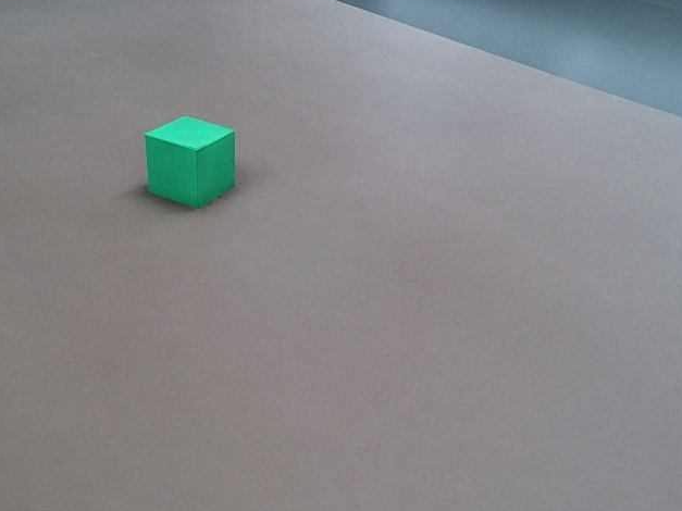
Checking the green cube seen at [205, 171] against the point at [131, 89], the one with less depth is the green cube seen at [205, 171].
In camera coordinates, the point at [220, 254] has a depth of 32.3 centimetres.
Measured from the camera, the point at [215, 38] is 66.7 centimetres away.
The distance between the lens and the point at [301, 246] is 33.7 centimetres.
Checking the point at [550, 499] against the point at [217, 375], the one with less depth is the point at [550, 499].
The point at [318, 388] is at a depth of 25.0 centimetres.
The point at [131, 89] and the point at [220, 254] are 25.6 centimetres apart.
